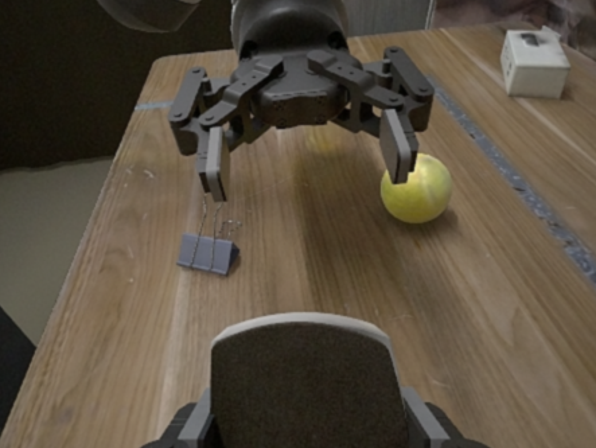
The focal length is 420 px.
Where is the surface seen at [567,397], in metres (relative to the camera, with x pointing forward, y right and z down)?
(0.282, 0.180, 0.116)

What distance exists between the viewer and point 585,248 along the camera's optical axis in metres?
0.381

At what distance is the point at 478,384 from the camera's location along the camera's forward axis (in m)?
0.293

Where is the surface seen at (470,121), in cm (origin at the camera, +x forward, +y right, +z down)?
(56.0, 22.7, -13.5)

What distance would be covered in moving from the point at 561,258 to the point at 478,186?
0.383 feet

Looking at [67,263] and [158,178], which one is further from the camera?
[67,263]

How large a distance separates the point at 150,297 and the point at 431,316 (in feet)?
0.785

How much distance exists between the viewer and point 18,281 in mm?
1594

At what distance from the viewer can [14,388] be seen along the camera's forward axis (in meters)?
0.648

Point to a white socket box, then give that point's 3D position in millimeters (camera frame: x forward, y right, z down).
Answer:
[530,54], at (594, 325, -237)

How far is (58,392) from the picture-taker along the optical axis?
1.013 ft

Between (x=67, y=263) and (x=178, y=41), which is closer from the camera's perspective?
(x=67, y=263)

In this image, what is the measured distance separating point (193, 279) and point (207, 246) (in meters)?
0.032

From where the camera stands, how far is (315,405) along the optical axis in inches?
4.65

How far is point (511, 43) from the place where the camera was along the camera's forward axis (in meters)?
0.628

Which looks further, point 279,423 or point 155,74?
point 155,74

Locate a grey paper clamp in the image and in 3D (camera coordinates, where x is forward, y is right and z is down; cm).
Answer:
[218,252], at (38.2, -7.2, 2.6)

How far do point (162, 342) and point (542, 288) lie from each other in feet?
1.032

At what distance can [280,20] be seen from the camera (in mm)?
261
